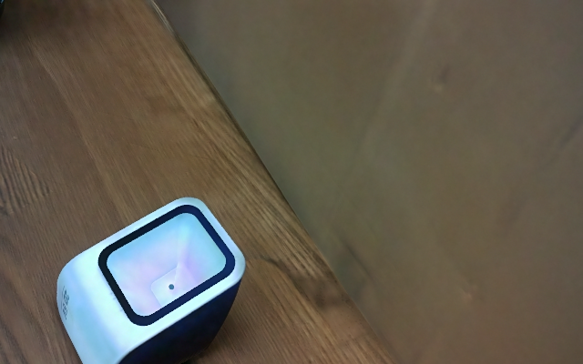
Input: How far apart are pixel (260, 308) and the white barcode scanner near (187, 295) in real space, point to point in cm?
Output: Straight-line distance, pixel (260, 308) to the white barcode scanner near (187, 295): 11.6 cm.
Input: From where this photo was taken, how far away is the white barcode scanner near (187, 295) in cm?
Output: The camera sees the white barcode scanner near (187, 295) at a depth of 43.4 cm.
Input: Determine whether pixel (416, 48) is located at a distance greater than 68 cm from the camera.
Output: no
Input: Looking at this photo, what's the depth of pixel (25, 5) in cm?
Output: The distance between the camera and pixel (25, 5) comes out to 79.5 cm.
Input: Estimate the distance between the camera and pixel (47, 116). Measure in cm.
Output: The depth of pixel (47, 116) is 65.3 cm.
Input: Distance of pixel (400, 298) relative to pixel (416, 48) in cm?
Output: distance from pixel (416, 48) to pixel (400, 298) is roughly 19.6 cm
